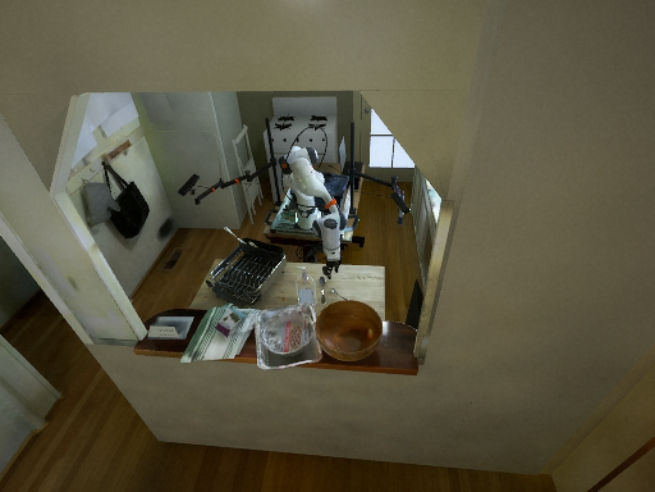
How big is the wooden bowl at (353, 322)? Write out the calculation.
True size ~ 28.5 cm
Edge pixels: (314, 330), (382, 330)
Size in the image = 382 - 314 = 68 px
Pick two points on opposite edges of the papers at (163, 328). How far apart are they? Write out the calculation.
True size ~ 18.2 cm
Edge pixels: (149, 328), (189, 328)
Size in the image = 189 - 149 = 40 px
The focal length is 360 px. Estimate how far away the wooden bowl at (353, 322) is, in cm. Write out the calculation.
Distance = focal length * true size / size in the image = 360 * 28.5 / 68 = 150.9 cm
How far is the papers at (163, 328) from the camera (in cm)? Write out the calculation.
Distance = focal length * true size / size in the image = 360 * 18.2 / 40 = 163.8 cm
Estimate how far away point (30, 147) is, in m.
1.045
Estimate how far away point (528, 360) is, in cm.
142.5
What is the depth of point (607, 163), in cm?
89.7
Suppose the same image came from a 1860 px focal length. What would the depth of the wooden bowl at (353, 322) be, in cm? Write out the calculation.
Distance = focal length * true size / size in the image = 1860 * 28.5 / 68 = 779.6 cm
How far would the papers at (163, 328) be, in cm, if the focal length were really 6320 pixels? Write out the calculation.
Distance = focal length * true size / size in the image = 6320 * 18.2 / 40 = 2875.6 cm
